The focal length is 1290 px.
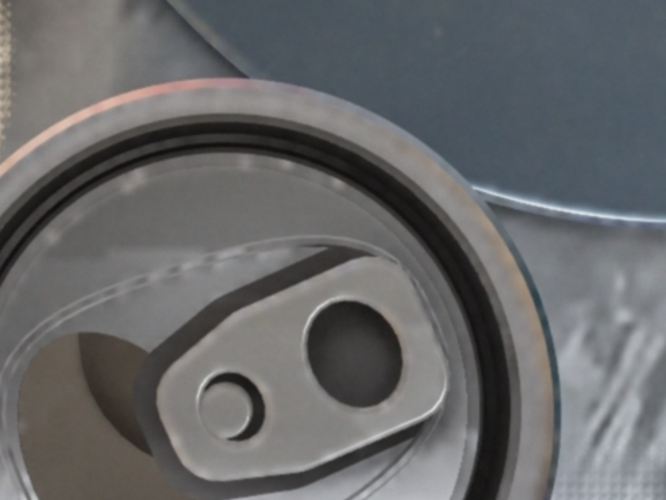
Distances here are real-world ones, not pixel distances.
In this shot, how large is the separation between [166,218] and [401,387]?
0.023m

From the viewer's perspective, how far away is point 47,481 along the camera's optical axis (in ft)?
0.474

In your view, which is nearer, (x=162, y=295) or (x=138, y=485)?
(x=162, y=295)

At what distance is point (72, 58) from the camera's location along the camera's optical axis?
0.753ft

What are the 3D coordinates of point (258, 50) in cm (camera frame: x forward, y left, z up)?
(22.8, 1.3, 3.5)

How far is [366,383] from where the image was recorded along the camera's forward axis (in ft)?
0.337

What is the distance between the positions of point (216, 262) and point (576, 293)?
14.6 cm

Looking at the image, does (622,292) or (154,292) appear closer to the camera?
(154,292)

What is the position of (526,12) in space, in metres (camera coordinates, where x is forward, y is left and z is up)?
(0.233, -0.034, 0.042)

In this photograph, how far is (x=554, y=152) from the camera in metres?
0.233

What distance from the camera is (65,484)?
0.152 metres

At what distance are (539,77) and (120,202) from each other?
14.5cm

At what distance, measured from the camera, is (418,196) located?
104 mm

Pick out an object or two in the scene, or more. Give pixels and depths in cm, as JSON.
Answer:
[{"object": "silver can", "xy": [288, 362], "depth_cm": 9.9}]

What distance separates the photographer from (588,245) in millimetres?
238

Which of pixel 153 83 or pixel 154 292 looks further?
pixel 153 83

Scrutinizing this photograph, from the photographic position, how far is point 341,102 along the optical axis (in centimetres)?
9.9

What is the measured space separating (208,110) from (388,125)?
14 millimetres
